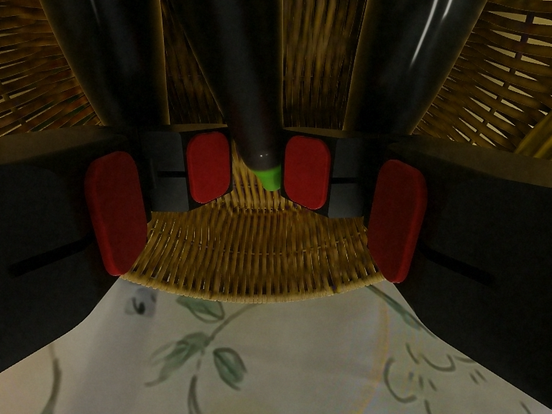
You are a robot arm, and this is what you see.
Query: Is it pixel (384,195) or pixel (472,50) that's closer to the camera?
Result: pixel (384,195)
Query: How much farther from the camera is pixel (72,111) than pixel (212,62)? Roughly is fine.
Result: approx. 5cm
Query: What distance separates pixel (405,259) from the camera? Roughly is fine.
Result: approx. 7cm
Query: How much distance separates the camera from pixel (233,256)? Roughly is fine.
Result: approx. 20cm
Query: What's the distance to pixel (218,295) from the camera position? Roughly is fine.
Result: approx. 18cm
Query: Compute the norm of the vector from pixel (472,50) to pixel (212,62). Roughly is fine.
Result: approx. 13cm
